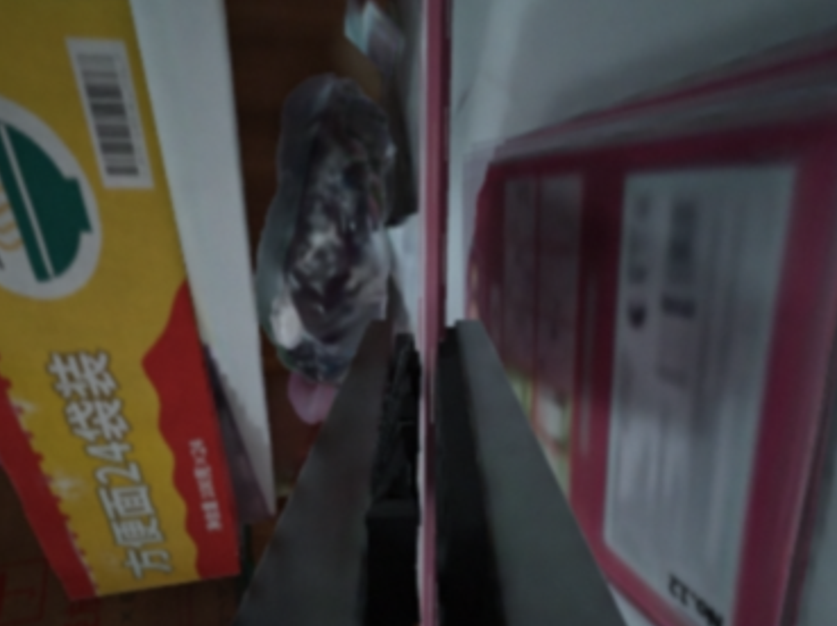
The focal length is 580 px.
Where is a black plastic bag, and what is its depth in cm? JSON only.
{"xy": [332, 164], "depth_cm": 36.0}
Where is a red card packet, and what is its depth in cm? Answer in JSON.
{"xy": [622, 300], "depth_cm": 16.7}
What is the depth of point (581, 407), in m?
0.195
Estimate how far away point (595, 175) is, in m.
0.173
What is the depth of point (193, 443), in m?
0.438
